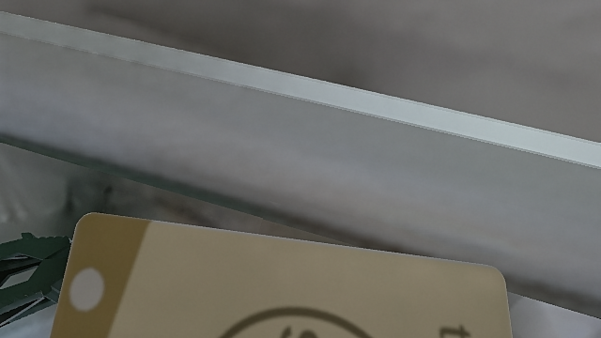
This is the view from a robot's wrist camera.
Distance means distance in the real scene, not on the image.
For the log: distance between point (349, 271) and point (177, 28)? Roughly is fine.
approx. 12cm
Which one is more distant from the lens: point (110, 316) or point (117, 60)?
point (110, 316)
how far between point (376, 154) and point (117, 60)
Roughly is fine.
approx. 3cm
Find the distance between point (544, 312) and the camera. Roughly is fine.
approx. 14cm
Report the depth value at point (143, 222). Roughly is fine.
approx. 12cm
